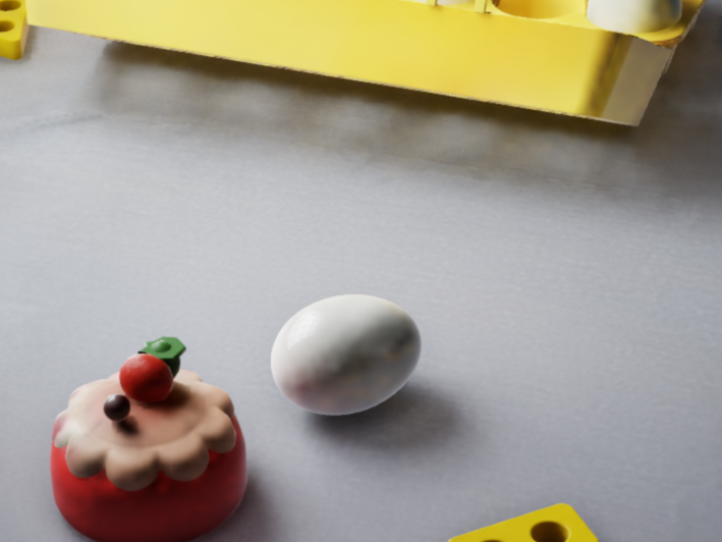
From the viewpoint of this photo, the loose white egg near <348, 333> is 30 inches away.
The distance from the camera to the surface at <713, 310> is 33 inches.
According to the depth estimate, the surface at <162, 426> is 29 inches from the camera.
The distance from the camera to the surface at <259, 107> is 39 inches.
